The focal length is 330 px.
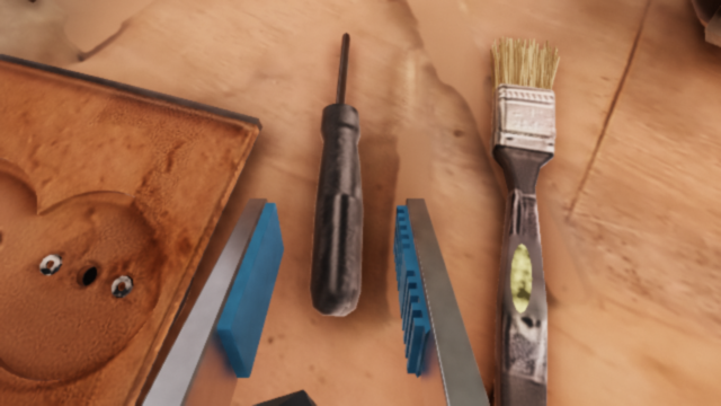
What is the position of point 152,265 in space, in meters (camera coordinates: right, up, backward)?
(-0.077, -0.023, -0.124)

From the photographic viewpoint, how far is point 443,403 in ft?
0.198

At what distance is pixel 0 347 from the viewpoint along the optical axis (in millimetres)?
115

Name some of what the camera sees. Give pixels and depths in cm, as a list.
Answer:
- paint brush (533,141): 14.7 cm
- black screwdriver (346,280): 11.6 cm

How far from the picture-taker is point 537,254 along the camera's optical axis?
0.425ft

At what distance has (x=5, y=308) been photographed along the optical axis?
119 millimetres

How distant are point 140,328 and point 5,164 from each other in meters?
0.095

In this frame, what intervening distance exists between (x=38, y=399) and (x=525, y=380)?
0.160 m

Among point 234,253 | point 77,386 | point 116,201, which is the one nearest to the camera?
point 234,253

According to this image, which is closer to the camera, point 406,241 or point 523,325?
point 406,241

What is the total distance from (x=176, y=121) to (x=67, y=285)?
0.243 ft

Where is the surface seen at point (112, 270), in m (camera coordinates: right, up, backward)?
(-0.092, -0.025, -0.124)

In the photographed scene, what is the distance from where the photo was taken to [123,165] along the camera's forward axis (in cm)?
13.6

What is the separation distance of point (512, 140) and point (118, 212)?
165mm

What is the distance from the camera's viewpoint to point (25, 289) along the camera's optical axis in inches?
4.78

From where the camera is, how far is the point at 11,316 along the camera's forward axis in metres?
0.118

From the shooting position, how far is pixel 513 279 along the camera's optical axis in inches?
4.95

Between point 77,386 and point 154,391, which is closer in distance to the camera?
point 154,391
